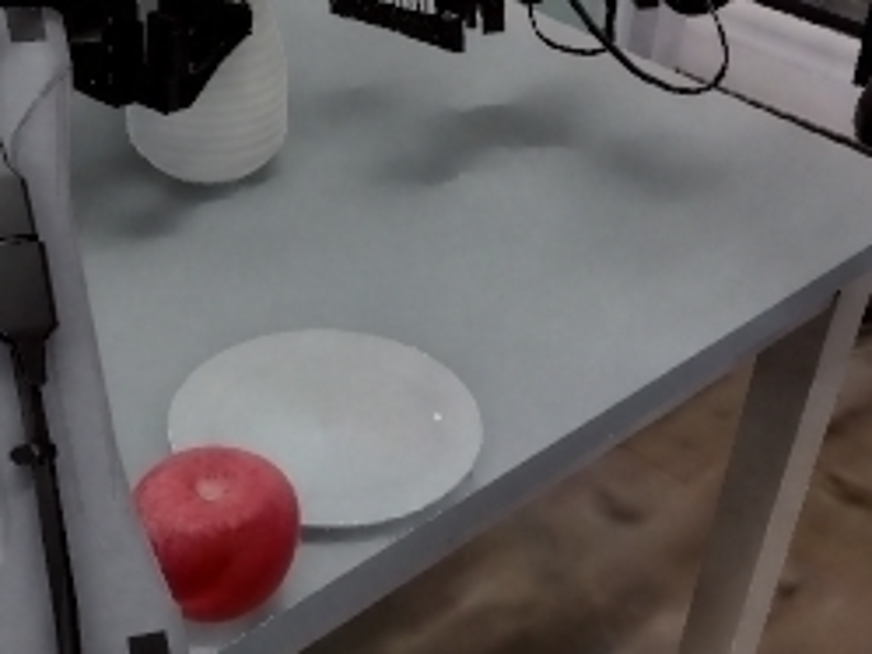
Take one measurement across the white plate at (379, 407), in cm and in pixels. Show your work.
Physical span ≈ 15.5 cm
Opposite edges: (168, 428), (483, 428)
Span in pixels = 483 - 168 = 315 px
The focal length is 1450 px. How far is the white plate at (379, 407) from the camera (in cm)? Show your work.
Distance = focal length * physical span / span in pixels = 1450 * 15.5 / 315 = 71.3 cm
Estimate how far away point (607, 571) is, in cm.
174.1
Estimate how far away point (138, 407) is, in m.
0.74
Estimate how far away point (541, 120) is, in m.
1.02
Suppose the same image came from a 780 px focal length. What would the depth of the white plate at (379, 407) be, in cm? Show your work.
Distance = focal length * physical span / span in pixels = 780 * 15.5 / 315 = 38.4 cm
